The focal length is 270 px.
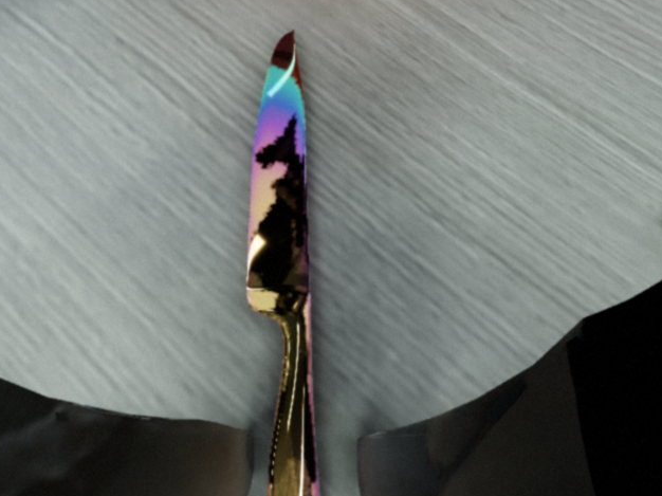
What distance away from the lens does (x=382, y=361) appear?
0.08 meters

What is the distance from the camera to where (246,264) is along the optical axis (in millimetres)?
86

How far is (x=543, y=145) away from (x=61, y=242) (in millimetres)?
166

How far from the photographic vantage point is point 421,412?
0.08 meters

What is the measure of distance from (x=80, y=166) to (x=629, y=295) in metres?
0.18

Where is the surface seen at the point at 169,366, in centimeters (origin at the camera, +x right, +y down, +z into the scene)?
(-4.7, 3.5, 7.9)

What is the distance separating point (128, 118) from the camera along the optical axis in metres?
0.10

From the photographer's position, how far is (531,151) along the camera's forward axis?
9.8 cm

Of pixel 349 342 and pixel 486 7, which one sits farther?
pixel 486 7

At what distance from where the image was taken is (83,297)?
0.08 m

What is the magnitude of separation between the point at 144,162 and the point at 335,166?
6.6 cm

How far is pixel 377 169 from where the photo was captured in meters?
0.10

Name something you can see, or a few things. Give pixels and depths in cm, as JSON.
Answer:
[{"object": "iridescent knife", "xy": [276, 153], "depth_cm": 9.2}]

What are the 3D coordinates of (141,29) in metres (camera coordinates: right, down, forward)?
(-0.074, -0.085, 0.106)

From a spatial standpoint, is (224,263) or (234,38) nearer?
(224,263)

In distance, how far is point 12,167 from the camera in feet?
0.30

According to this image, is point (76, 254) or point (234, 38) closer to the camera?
point (76, 254)

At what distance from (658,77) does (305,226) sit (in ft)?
0.49
